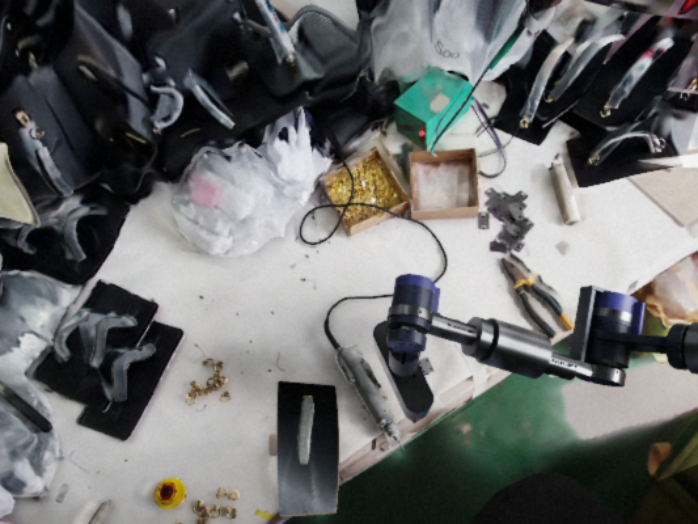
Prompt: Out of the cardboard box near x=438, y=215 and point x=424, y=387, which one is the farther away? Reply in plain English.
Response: The cardboard box near x=438, y=215.

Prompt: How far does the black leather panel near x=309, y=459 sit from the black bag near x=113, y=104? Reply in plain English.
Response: roughly 0.81 metres

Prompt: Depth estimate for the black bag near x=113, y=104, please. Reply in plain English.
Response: That's 1.47 metres.

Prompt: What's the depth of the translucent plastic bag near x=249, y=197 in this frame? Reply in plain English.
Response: Roughly 1.47 metres.

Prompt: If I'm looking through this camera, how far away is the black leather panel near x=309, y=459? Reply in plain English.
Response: It's 1.29 metres away.

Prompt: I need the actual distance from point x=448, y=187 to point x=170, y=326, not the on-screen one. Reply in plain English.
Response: About 0.64 metres apart.

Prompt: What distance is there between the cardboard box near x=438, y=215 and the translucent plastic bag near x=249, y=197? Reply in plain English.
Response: Just about 0.39 metres.

